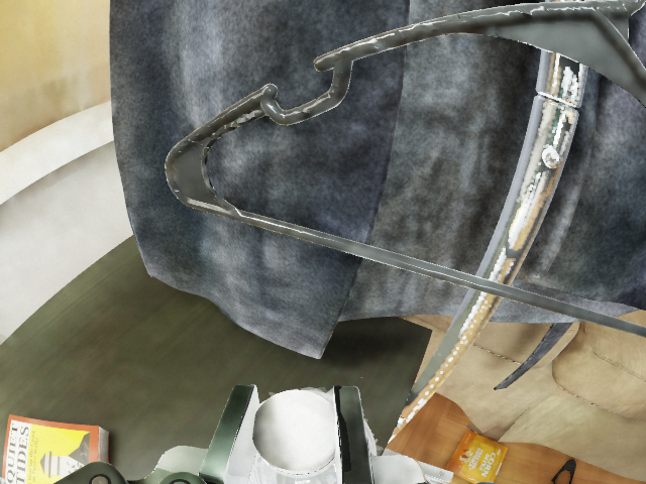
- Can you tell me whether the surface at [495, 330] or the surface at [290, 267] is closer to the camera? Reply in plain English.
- Closer: the surface at [290, 267]
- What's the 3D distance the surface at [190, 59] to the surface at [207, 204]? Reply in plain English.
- Around 10 centimetres.
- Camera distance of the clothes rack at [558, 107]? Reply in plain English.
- 8 centimetres, roughly.
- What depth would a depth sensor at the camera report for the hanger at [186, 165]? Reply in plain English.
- Roughly 16 centimetres from the viewpoint.
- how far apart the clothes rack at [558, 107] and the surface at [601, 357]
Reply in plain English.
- ~45 centimetres
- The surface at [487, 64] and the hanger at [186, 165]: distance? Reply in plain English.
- 23 centimetres
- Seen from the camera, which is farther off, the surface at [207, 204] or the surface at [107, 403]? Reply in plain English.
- The farther one is the surface at [107, 403].
